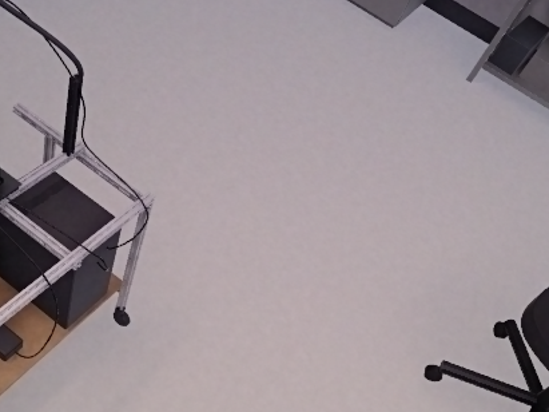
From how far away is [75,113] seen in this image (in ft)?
4.620

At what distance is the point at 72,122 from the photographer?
55.54 inches

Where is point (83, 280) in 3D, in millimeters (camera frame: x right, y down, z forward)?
(-445, 172, 1497)

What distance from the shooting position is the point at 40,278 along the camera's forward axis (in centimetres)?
125.0

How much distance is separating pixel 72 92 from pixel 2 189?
0.251 meters

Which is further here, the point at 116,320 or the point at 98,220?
the point at 116,320

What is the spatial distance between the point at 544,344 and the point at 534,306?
0.106 meters

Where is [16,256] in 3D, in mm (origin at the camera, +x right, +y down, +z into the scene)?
(-614, 118, 1523)

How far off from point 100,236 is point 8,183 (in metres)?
0.225

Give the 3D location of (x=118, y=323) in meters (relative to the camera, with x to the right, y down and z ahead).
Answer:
(-0.449, 0.335, 1.844)

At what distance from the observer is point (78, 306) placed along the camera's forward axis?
157.2 centimetres

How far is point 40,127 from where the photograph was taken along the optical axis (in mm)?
1548

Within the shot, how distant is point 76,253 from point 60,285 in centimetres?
20.2

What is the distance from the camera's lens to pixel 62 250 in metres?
1.340

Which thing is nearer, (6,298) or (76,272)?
(76,272)

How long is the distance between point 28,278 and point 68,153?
33.3cm

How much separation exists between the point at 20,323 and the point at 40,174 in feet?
1.329

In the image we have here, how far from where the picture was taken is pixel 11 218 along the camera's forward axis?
136.0 centimetres

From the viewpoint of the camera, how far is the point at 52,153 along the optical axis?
1603 mm

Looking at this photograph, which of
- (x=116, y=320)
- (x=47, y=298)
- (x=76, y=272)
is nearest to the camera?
(x=76, y=272)

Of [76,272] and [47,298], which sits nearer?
[76,272]

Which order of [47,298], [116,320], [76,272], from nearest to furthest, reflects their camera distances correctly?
[76,272], [47,298], [116,320]

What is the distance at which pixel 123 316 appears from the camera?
1.817 metres
